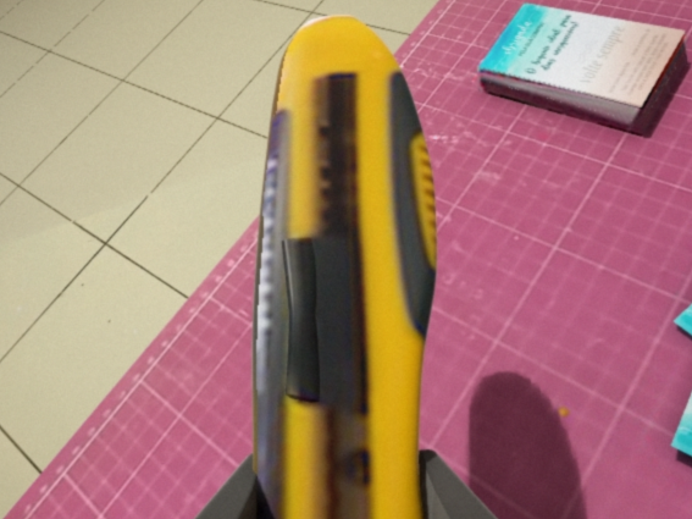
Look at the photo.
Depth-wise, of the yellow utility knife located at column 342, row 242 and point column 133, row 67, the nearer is the yellow utility knife located at column 342, row 242.
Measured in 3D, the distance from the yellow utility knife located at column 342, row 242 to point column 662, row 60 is 22.1 cm.
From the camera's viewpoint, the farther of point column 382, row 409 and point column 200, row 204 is point column 200, row 204.
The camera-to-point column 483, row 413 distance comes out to 20.6 cm.
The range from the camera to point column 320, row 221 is 10.7 cm.
